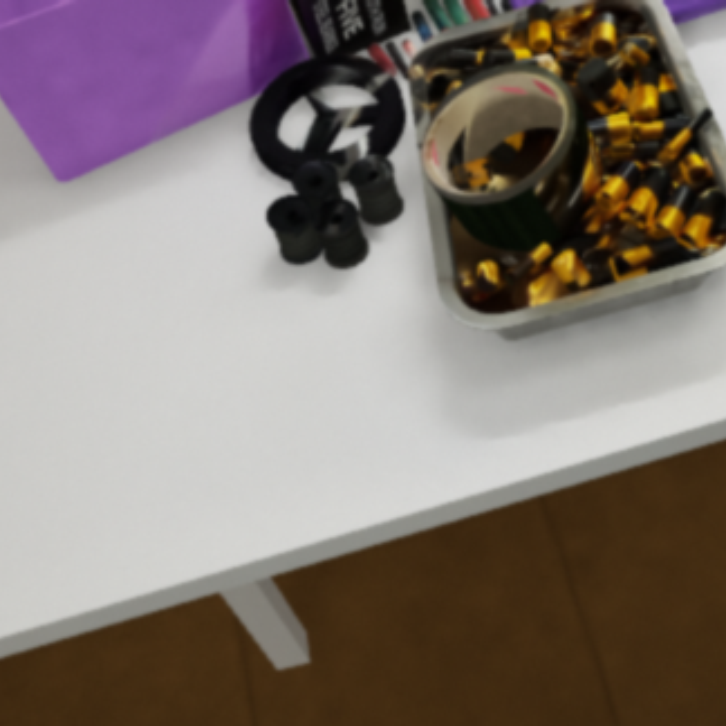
Q: For the dark green tape roll, is its width over 6in? Yes or no?
A: No
Q: How far from the camera would you say the dark green tape roll is?
A: 29.6in
